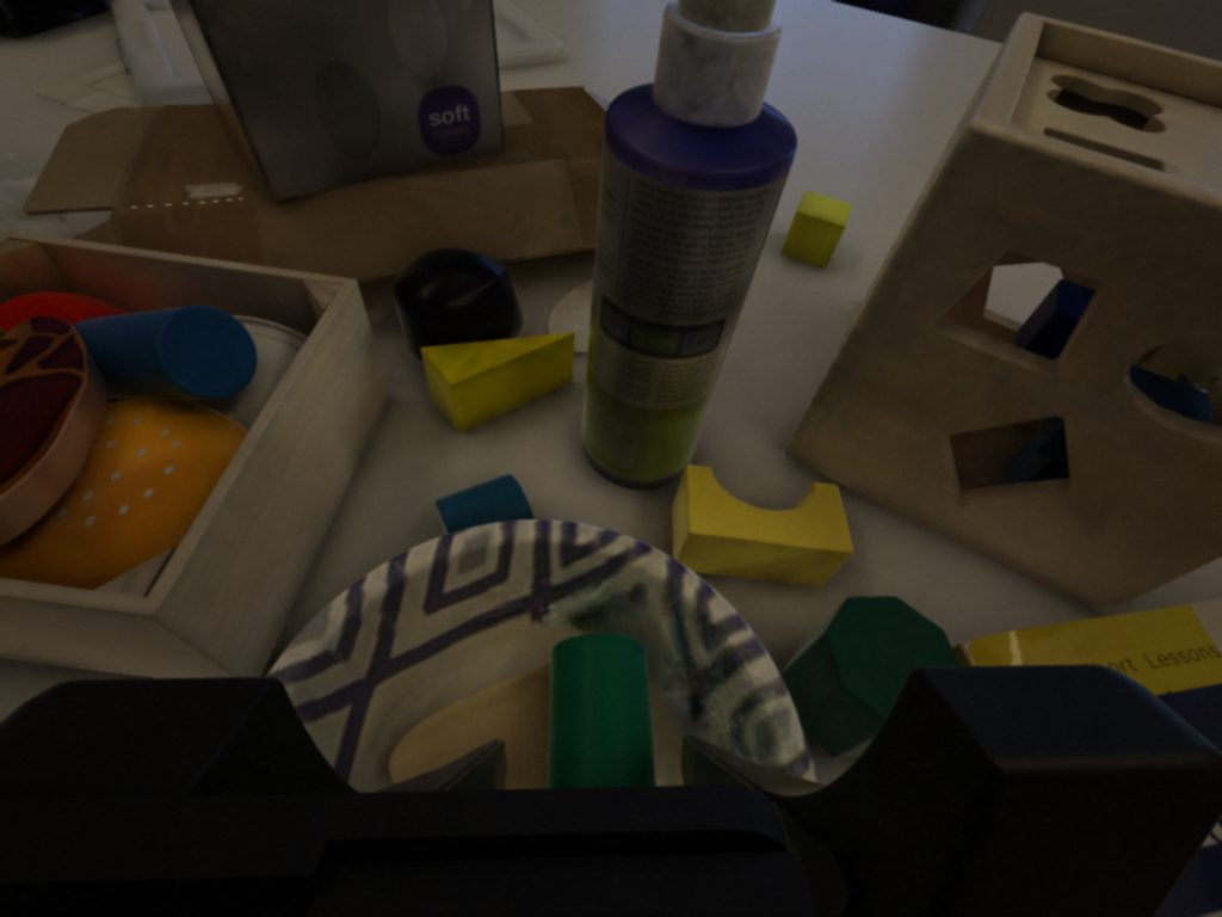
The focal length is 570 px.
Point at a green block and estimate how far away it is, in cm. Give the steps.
Position in the image: (615, 705)
Endpoints: (548, 711), (650, 711)
Apparent size = 650 − 548 = 102 px
Physical size ≈ 2.8 cm
Distance from the camera = focal length × physical size ÷ apparent size = 570 × 2.8 ÷ 102 = 15.6 cm
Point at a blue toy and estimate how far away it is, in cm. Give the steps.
Position in the image: (199, 348)
Endpoints: (161, 309), (172, 399)
Apparent size = √((172 − 161)² + (399 − 309)²) = 91 px
Physical size ≈ 2.8 cm
Distance from the camera = focal length × physical size ÷ apparent size = 570 × 2.8 ÷ 91 = 17.5 cm
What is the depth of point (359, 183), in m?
0.26
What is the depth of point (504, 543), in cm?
17.9
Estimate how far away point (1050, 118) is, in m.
0.19
